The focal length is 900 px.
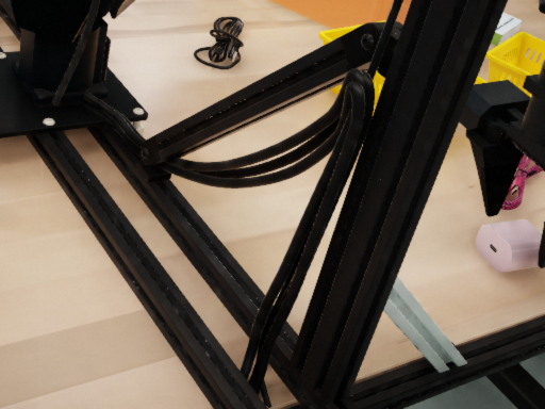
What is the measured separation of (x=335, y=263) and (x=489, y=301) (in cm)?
23.1

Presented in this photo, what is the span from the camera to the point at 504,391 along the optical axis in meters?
1.660

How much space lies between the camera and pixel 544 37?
4.016 feet

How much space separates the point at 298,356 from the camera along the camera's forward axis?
1.869 ft

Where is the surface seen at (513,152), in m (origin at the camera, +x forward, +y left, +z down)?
(0.753, -0.201, -0.043)

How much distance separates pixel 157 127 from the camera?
81.1cm

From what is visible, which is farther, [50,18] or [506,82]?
[506,82]

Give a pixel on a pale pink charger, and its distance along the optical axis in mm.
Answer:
(514, 245), 736 mm

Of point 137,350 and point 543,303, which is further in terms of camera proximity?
point 543,303

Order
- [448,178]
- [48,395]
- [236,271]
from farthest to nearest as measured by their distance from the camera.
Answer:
[448,178] → [236,271] → [48,395]

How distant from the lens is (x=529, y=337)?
689 millimetres

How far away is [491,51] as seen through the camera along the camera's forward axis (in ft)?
3.222

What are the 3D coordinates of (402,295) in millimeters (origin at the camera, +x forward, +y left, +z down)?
(546, -79, 55)

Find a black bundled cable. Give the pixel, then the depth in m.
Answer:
[231,46], 0.938 m

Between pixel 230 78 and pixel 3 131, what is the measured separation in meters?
0.281

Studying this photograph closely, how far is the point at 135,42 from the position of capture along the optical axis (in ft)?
3.073

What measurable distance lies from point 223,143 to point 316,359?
1.014ft

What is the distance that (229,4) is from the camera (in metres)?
1.070

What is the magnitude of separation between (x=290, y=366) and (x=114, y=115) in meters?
0.280
